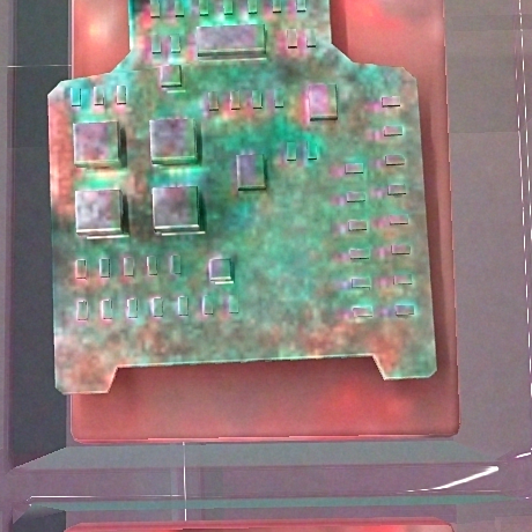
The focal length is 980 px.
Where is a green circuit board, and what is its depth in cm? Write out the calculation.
Pixel: (216, 164)
Endpoints: (50, 199), (424, 182)
Span in pixels = sqrt((424 - 50)**2 + (199 - 182)**2) = 374 px
Actual span ~ 5.4 cm
Depth = focal length * actual span / span in pixels = 980 * 5.4 / 374 = 14.1 cm
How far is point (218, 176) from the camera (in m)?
0.143
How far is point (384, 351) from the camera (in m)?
0.140
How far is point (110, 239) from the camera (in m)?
0.141
